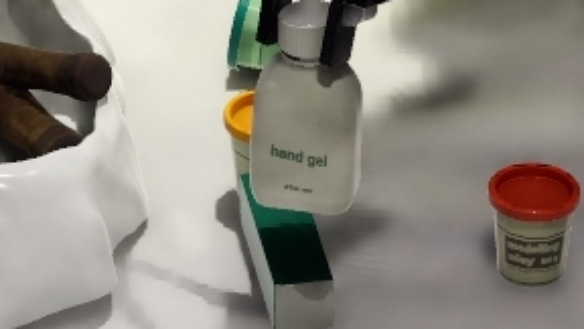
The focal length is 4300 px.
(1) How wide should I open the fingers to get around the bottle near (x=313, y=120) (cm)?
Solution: roughly 6 cm
